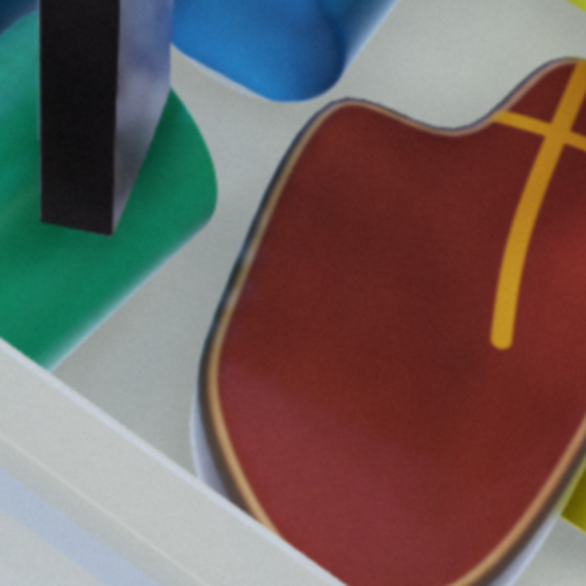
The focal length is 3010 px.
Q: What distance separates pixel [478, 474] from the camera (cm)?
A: 30.6 cm.
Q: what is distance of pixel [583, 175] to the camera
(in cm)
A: 32.9 cm.
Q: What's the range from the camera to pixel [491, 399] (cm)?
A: 31.2 cm.
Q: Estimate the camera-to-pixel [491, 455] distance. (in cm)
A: 30.8 cm.
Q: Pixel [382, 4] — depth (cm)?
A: 33.5 cm.
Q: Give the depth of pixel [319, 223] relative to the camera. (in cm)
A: 32.2 cm.
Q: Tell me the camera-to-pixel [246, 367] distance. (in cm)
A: 31.0 cm.
